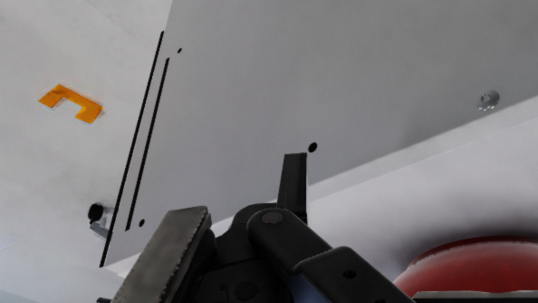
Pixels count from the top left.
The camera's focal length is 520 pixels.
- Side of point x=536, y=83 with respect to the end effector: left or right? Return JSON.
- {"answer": "right"}
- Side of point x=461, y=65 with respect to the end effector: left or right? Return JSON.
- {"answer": "right"}
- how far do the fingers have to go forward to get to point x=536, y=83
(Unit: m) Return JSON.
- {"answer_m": 0.031}
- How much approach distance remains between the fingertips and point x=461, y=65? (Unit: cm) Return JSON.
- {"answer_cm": 5.8}
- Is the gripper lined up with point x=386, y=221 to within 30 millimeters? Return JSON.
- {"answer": false}
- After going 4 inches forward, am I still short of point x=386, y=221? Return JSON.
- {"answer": false}
